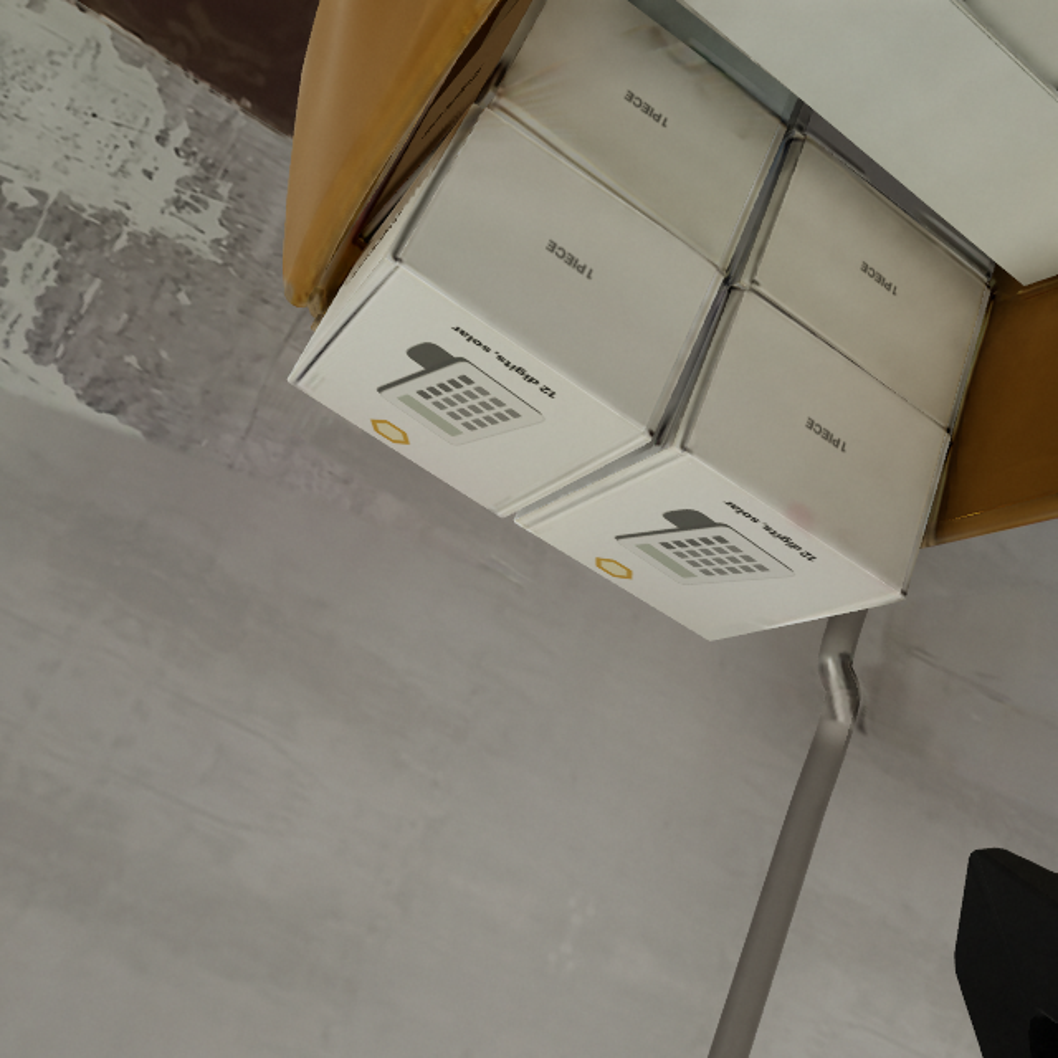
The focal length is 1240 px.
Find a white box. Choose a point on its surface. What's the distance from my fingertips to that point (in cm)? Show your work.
Where the fingertips would meet: pixel (482, 931), depth ≈ 11.3 cm
White box: pixel (529, 308), depth ≈ 48.3 cm
Ahead = object depth − fingertip depth = 48.3 − 11.3 = 37.0 cm
Right of the fingertips ≈ 0.5 cm
Down from the fingertips ≈ -12.3 cm
Distance = √(ahead² + right² + down²) = √(37.0² + 0.5² + (-12.3)²) = 39.0 cm
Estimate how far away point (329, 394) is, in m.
0.59
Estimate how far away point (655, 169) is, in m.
0.52
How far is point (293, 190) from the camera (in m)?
0.62
